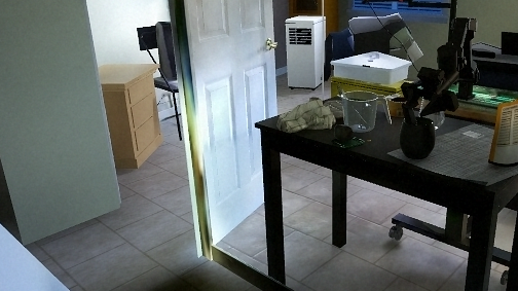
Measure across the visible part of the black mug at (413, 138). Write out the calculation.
Actual size ~ 10.5 cm
Edge pixels: (398, 138), (435, 138)
Size in the image = 435 - 398 = 37 px
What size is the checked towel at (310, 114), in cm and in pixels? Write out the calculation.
Actual size ~ 19.5 cm
Edge pixels: (278, 118), (332, 113)
Size in the image = sqrt((332 - 278)**2 + (118 - 113)**2) = 54 px
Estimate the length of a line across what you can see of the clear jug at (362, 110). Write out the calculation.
Actual size ~ 15.5 cm
Edge pixels: (343, 115), (387, 104)
Size in the image = sqrt((387 - 343)**2 + (115 - 104)**2) = 45 px
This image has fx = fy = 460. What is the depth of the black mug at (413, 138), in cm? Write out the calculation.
Depth = focal length * actual size / size in the image = 460 * 10.5 / 37 = 130.5 cm
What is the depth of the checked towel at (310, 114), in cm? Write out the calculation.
Depth = focal length * actual size / size in the image = 460 * 19.5 / 54 = 166.1 cm
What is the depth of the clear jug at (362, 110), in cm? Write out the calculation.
Depth = focal length * actual size / size in the image = 460 * 15.5 / 45 = 158.4 cm
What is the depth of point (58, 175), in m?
2.385
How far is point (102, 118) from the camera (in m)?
2.503
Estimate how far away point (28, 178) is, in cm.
227.9
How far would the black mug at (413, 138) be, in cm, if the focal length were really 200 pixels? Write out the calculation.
Depth = focal length * actual size / size in the image = 200 * 10.5 / 37 = 56.8 cm
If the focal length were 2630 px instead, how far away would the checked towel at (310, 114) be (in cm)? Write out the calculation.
Depth = focal length * actual size / size in the image = 2630 * 19.5 / 54 = 949.7 cm
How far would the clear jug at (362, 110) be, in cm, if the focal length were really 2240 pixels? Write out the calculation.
Depth = focal length * actual size / size in the image = 2240 * 15.5 / 45 = 771.6 cm
